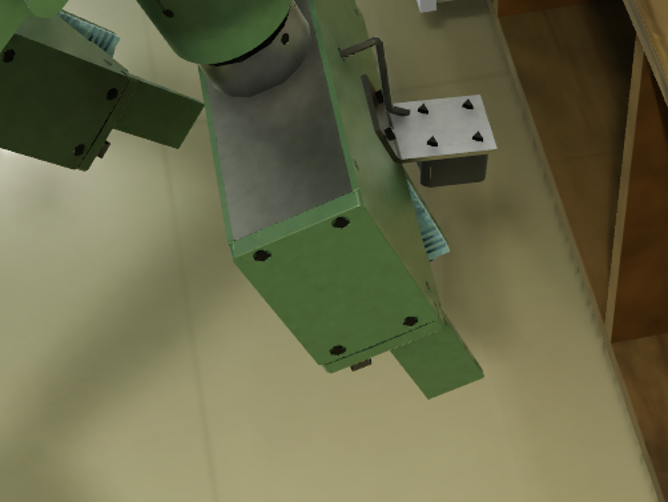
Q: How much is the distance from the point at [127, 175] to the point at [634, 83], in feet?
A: ~2 feet
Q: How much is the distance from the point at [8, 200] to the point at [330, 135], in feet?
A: ~4 feet
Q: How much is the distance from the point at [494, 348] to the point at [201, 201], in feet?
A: ~1 foot
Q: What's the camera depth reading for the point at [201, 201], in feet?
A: ~5 feet
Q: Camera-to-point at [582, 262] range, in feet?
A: ~4 feet
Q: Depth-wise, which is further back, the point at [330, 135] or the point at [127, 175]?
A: The point at [127, 175]
